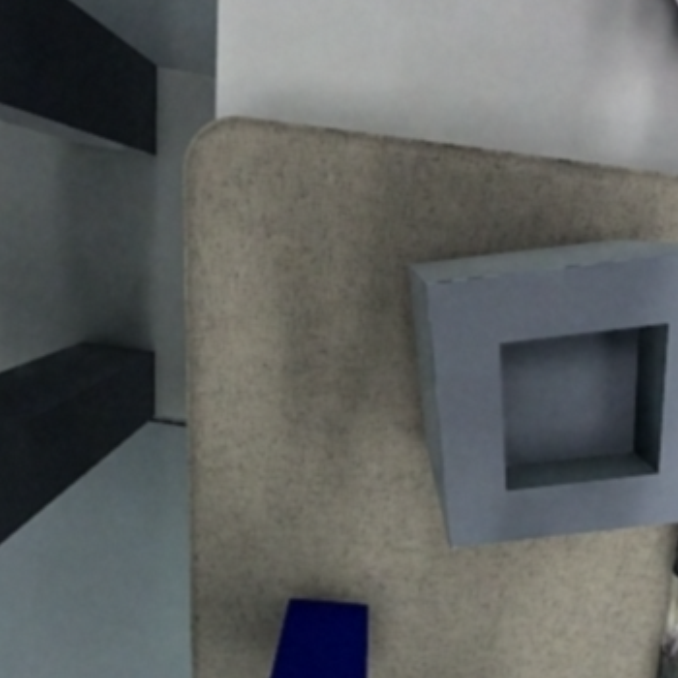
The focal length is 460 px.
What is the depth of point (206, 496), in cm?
23.4
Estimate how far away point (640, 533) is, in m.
0.246
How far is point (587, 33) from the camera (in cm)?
22.2
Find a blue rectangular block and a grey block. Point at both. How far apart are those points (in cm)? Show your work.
Blue rectangular block: pixel (332, 673), depth ≈ 21.3 cm
Grey block: pixel (613, 415), depth ≈ 15.8 cm
Difference across the image ≈ 16.2 cm
Depth difference = 21.3 − 15.8 = 5.5 cm
Distance = √(difference across the image² + depth difference²) = √(16.2² + 5.5²) = 17.1 cm
